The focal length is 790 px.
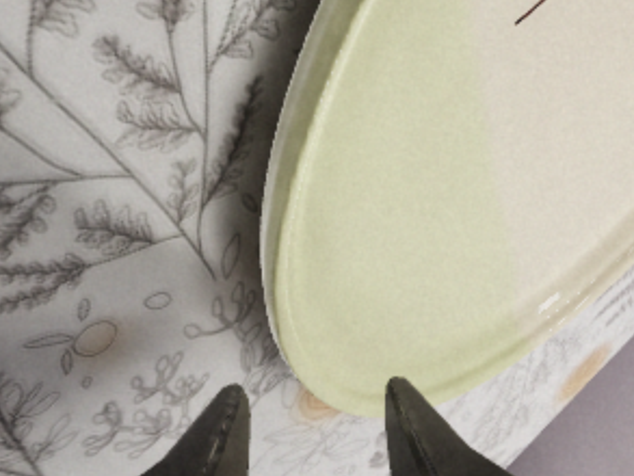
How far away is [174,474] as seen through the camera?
0.100 meters

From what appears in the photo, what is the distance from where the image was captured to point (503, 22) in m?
0.155

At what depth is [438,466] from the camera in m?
0.101

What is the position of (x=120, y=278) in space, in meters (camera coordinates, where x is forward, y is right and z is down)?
(0.144, -0.036, 0.007)

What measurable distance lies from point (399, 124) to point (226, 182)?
3.6 centimetres

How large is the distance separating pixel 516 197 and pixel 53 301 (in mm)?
121

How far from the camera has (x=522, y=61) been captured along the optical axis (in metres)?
0.168

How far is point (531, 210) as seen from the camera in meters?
0.216

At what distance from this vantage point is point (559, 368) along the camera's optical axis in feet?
1.217

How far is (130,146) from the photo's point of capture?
12.7 cm

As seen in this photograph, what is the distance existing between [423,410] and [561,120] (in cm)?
10.0

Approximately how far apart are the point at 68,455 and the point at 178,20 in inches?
3.86

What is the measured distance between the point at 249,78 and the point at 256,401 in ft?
0.325

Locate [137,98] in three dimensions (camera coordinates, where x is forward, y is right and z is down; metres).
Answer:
(0.122, -0.028, -0.022)

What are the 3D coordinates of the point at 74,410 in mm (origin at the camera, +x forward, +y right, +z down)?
(159, -49, 35)

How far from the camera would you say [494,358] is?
10.28 inches

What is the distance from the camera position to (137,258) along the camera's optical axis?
0.144 m
